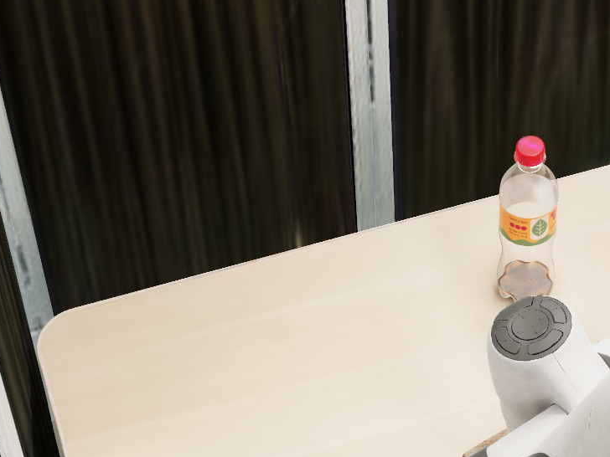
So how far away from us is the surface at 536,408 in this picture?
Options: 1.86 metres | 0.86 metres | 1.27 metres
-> 1.86 metres
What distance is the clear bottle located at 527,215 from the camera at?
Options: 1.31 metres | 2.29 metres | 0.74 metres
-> 2.29 metres
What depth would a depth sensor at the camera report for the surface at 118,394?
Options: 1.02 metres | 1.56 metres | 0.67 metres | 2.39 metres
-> 2.39 metres
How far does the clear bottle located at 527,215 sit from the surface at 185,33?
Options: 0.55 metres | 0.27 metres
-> 0.55 metres
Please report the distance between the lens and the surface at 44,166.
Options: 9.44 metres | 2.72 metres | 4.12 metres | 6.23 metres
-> 2.72 metres
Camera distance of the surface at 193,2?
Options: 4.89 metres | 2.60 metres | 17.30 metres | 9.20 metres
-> 2.60 metres
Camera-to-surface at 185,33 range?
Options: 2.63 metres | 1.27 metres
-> 2.63 metres
